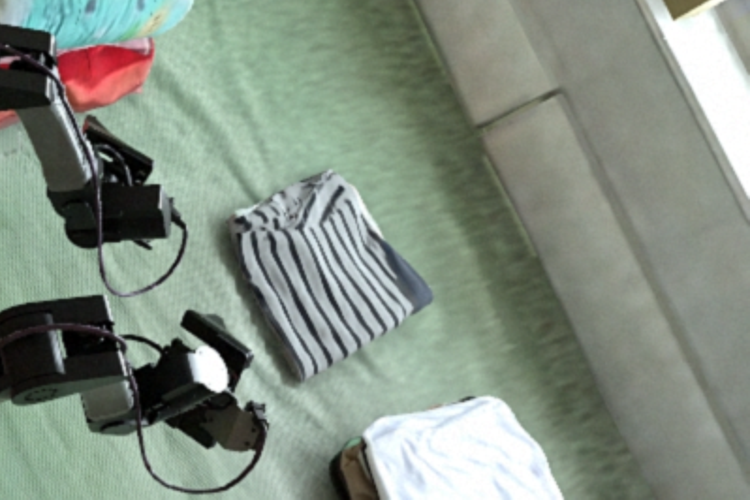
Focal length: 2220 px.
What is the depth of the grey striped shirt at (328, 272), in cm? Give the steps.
Physical span ≈ 26.4 cm
Edges: (281, 190), (368, 342)
Apparent span = √((368 − 281)² + (342 − 190)²) = 175 px
Depth = focal length × physical span ÷ apparent span = 2220 × 26.4 ÷ 175 = 334.9 cm
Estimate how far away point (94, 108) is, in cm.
312.5
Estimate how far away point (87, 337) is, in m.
2.327
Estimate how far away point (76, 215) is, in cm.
269.6
